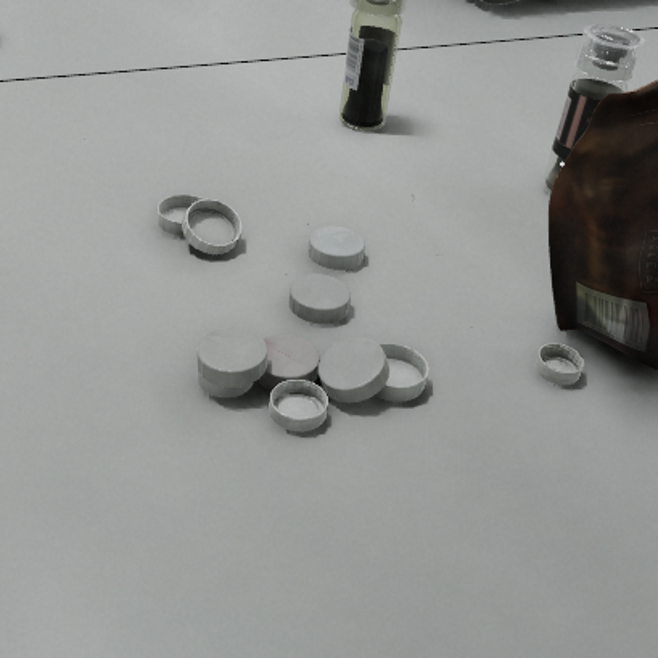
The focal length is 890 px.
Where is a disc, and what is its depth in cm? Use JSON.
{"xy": [359, 378], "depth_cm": 49.4}
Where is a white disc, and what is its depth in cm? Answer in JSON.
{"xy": [240, 353], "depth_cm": 49.2}
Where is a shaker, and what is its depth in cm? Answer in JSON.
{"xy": [367, 32], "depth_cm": 74.3}
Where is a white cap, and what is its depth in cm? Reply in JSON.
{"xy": [320, 246], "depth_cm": 61.1}
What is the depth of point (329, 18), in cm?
103.1
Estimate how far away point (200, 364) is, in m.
0.49
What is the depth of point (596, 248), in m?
0.54
